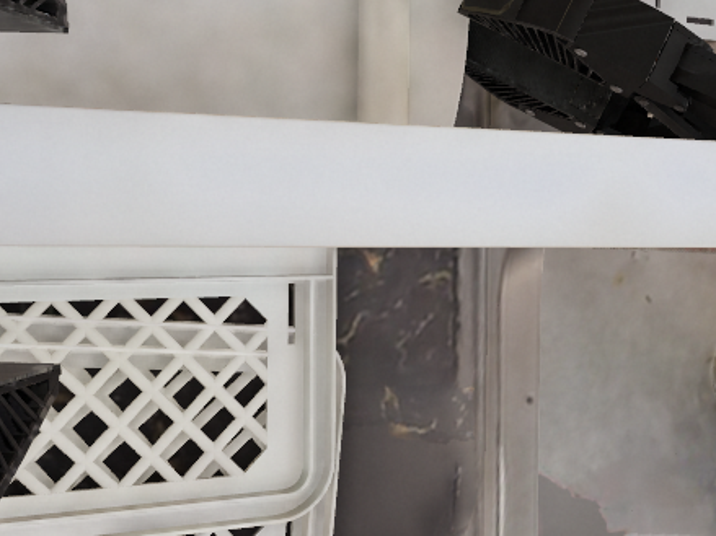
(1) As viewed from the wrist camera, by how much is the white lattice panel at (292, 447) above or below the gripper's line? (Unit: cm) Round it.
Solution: down 10
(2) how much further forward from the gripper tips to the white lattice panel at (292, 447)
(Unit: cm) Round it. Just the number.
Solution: 32
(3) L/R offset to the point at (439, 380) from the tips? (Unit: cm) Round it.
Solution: right 2
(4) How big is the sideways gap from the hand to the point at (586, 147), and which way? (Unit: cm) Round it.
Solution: right 9
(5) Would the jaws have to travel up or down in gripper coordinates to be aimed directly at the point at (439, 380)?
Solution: down
